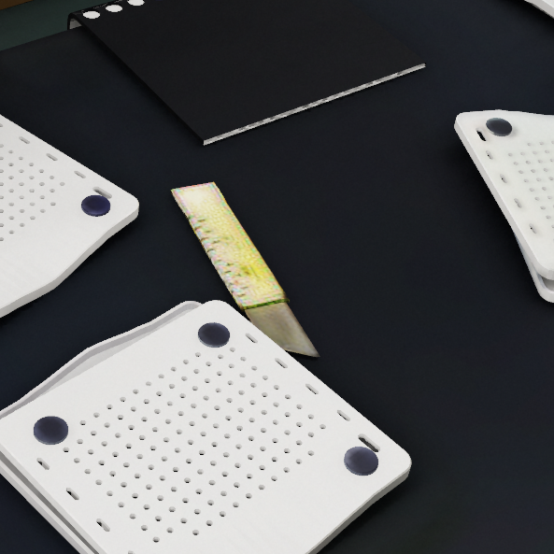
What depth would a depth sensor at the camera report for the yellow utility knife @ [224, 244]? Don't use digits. five hundred forty-five millimetres
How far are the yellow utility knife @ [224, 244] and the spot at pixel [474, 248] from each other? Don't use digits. one hundred four millimetres
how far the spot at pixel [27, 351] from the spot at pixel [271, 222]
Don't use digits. one hundred twenty-two millimetres
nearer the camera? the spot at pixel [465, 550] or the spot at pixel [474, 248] the spot at pixel [465, 550]
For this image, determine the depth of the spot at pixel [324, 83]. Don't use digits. six hundred thirty-two millimetres
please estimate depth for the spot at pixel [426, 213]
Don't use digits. five hundred seventy-eight millimetres
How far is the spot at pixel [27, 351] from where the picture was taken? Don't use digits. four hundred ninety-six millimetres
